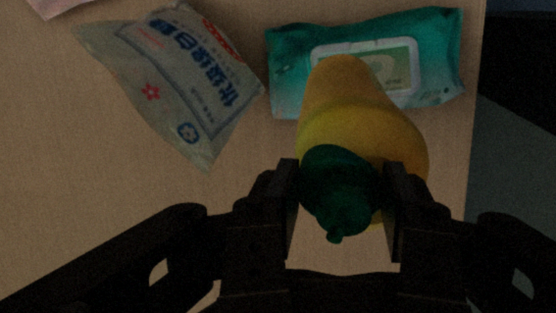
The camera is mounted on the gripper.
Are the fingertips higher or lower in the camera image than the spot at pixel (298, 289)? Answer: higher
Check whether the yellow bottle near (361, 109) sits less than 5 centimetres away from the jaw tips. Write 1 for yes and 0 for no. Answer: 1
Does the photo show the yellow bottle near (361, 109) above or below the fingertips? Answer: above
